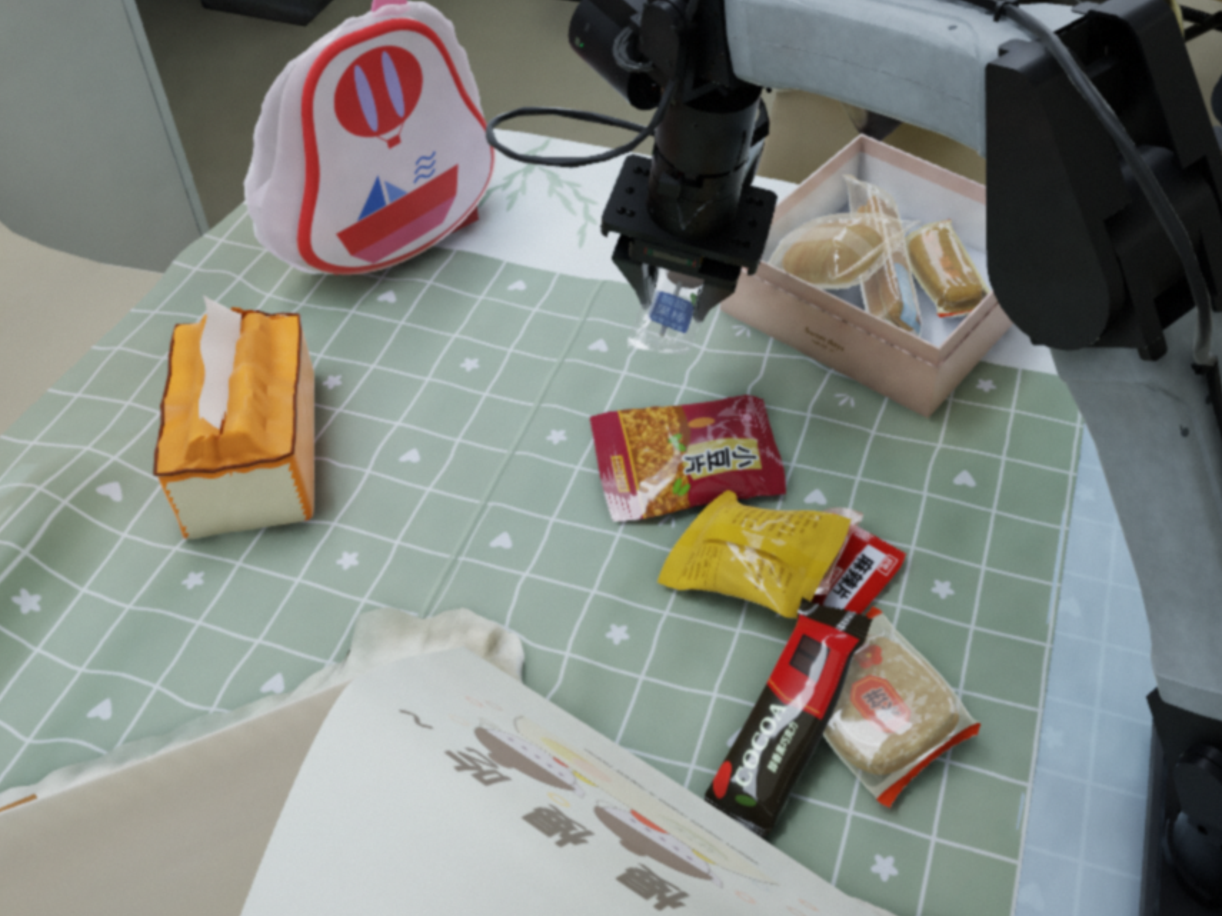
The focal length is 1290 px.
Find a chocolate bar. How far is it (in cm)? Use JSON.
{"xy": [783, 726], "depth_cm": 74.8}
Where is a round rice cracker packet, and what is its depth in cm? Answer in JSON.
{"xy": [892, 679], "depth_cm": 77.0}
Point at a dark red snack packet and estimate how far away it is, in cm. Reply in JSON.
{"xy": [649, 465], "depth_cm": 90.8}
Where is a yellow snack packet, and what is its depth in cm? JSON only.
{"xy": [709, 553], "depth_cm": 83.2}
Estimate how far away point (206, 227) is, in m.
2.154
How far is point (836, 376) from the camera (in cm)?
98.9
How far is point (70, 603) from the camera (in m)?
0.838
